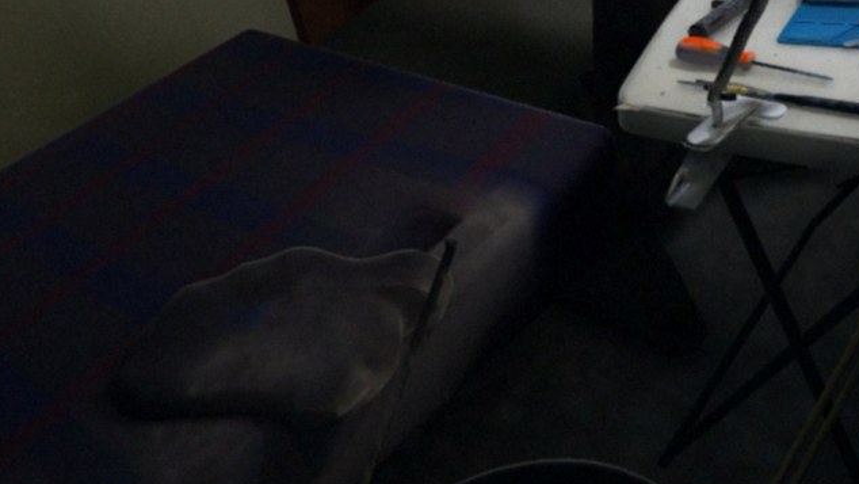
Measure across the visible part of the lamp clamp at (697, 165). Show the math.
Physical size ≈ 13.8 cm
Opposite edges: (662, 203), (759, 99)
Apparent size = √((759 - 662)² + (203 - 99)²) = 142 px
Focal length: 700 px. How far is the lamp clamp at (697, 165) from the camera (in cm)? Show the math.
Depth = focal length × physical size / apparent size = 700 × 13.8 / 142 = 68.0 cm
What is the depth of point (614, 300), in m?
1.415
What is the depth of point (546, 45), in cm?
234.9
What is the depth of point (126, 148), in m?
1.488
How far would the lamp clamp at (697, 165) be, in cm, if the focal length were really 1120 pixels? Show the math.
Depth = focal length × physical size / apparent size = 1120 × 13.8 / 142 = 108.8 cm
